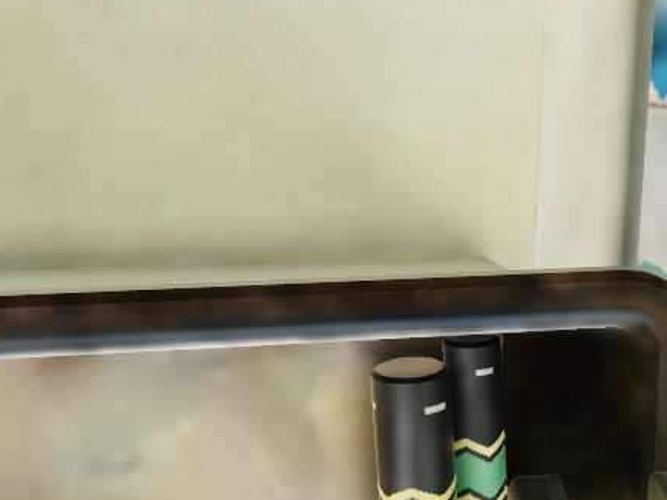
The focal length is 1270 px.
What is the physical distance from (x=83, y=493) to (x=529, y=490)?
0.086 m

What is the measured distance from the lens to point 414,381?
0.206 meters

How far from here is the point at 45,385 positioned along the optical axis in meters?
0.207

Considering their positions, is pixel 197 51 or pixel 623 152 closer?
pixel 197 51

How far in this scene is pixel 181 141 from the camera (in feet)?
0.753

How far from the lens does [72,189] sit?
22.8 cm

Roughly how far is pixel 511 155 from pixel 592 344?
0.057 metres

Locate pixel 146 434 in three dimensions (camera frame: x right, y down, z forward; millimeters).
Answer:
(-31, 30, 212)

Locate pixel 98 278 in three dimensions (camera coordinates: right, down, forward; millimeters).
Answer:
(-41, 5, 223)

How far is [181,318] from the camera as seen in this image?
16.8 cm

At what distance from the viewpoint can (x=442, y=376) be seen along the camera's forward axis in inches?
8.20

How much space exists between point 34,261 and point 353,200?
0.059 metres

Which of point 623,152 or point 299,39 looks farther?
point 623,152

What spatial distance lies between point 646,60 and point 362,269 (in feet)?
0.240

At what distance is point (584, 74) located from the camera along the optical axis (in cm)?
24.4

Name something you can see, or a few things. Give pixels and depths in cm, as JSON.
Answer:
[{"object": "large battery", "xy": [408, 474], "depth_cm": 20.9}]

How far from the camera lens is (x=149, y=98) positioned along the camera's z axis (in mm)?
226
